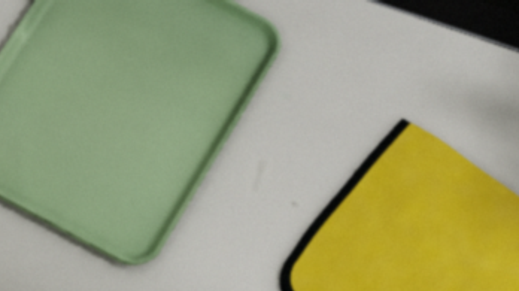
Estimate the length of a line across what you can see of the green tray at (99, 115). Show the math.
Physical size ≈ 26.2 cm
Opposite edges: (10, 36), (215, 159)
Apparent size = sqrt((215 - 10)^2 + (159 - 36)^2) = 239 px
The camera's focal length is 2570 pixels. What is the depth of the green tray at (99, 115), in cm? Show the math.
Depth = focal length * physical size / apparent size = 2570 * 26.2 / 239 = 281.7 cm
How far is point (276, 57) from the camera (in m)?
2.870
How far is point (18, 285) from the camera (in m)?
2.679
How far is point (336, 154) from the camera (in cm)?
284.3
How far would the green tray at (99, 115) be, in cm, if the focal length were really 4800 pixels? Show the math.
Depth = focal length * physical size / apparent size = 4800 * 26.2 / 239 = 526.2 cm
